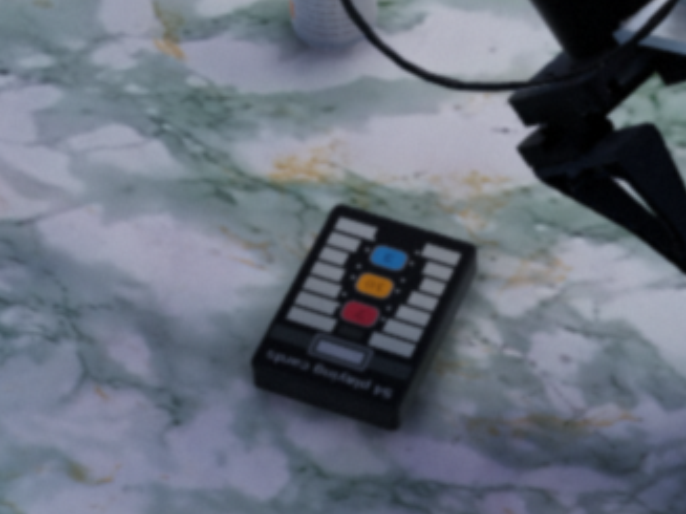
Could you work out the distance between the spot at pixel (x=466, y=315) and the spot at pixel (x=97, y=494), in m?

0.18

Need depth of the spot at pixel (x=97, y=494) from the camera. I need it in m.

1.23

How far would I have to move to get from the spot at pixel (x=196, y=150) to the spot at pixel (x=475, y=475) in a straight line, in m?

0.22

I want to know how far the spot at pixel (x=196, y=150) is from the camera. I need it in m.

1.34

